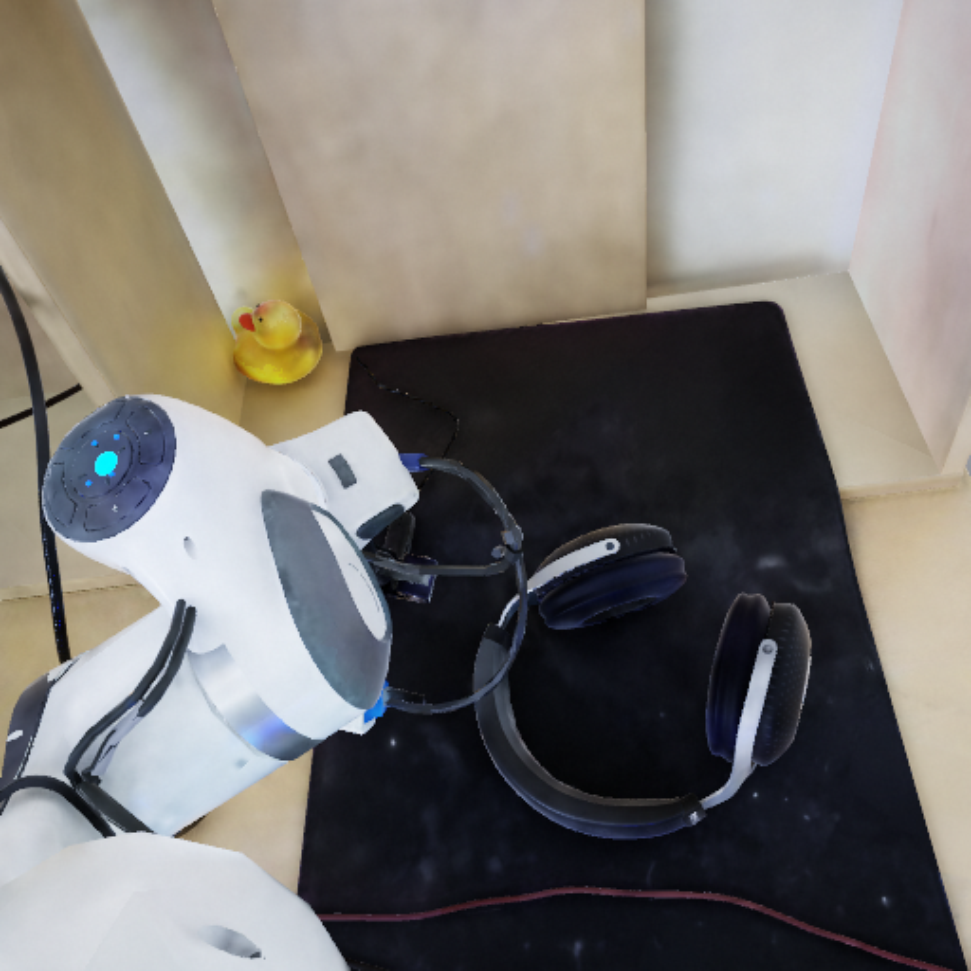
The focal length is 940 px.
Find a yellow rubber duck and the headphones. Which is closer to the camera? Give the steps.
Yellow rubber duck: pixel (283, 357), depth: about 86.4 cm
Headphones: pixel (755, 653), depth: about 57.5 cm
Compare the depths: 57.5 < 86.4
Closer: headphones
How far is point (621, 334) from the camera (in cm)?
86.8
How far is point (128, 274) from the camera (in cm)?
67.2
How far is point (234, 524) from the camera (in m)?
0.412
